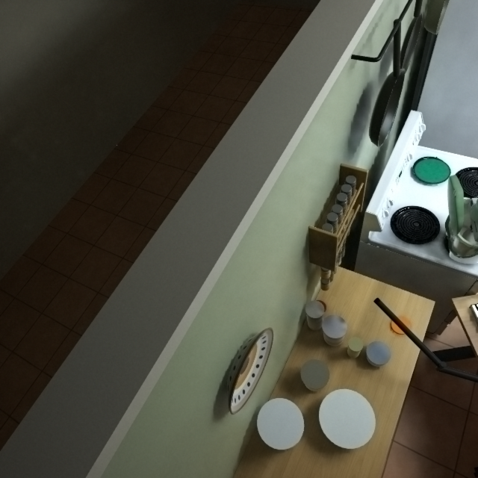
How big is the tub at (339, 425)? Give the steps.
Actual size ≈ 22.4 cm
Edges: (327, 438), (366, 399)
Apparent size = √((366 − 327)² + (438 − 399)²) = 55 px
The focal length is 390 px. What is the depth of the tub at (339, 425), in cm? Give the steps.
Distance from the camera = focal length × actual size ÷ apparent size = 390 × 22.4 ÷ 55 = 158.8 cm
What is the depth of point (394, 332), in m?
1.812
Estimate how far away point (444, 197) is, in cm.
214.8
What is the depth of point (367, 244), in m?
2.126
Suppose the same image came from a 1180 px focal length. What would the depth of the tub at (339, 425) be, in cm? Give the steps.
Distance from the camera = focal length × actual size ÷ apparent size = 1180 × 22.4 ÷ 55 = 480.6 cm
